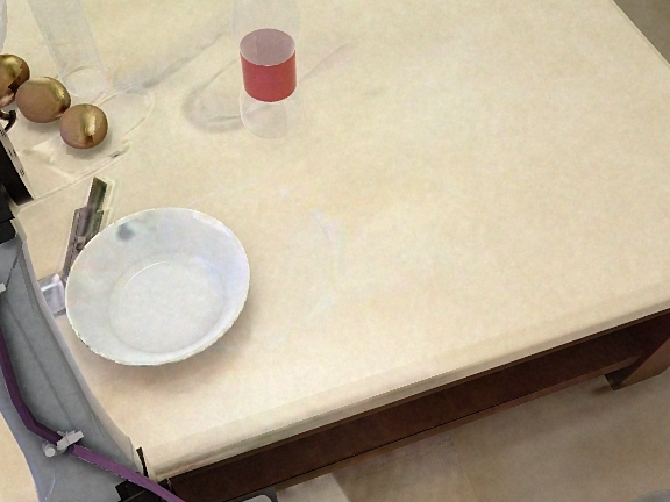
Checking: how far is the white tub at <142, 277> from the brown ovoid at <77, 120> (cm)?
21.5 cm
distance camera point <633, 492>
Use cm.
104.2 cm
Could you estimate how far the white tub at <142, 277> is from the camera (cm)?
70.5 cm
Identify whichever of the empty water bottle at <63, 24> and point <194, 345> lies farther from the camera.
The empty water bottle at <63, 24>
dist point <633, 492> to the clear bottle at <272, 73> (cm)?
84.7 cm
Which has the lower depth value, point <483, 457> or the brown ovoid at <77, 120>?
The brown ovoid at <77, 120>
